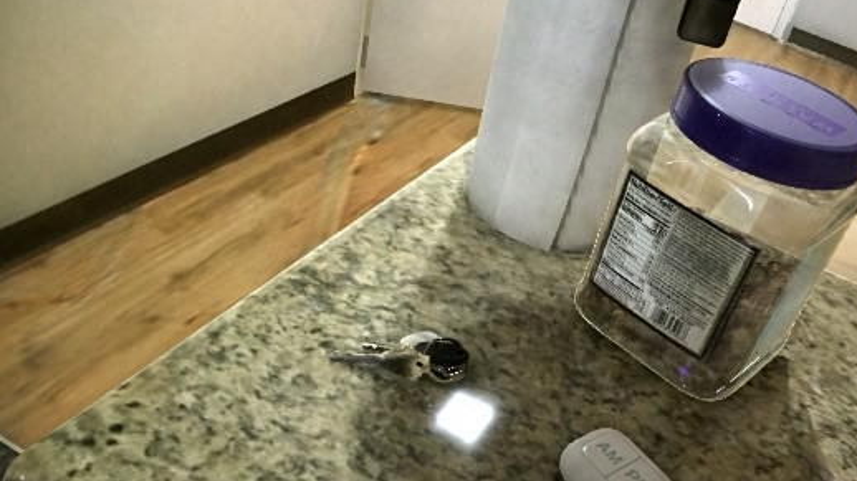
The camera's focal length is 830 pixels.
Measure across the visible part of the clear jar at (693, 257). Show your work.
Real span ≈ 13.5 cm
Edges: (602, 225), (808, 297)
Span in the image = sqrt((808 - 602)^2 + (297 - 225)^2) = 218 px
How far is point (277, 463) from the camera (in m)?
0.407
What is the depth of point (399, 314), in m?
0.515
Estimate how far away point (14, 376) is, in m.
1.599
